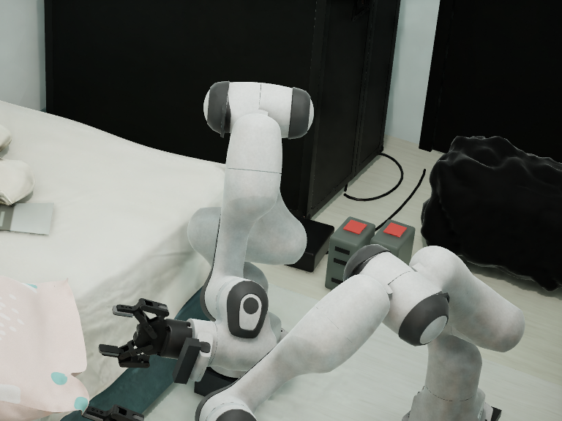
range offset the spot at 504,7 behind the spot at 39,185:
2.7 feet
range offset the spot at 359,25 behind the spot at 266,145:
3.4 feet
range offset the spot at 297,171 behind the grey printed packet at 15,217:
2.6 feet
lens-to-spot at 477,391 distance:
10.2 feet
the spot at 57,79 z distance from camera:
13.5 feet
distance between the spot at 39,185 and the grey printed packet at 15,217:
0.5 feet
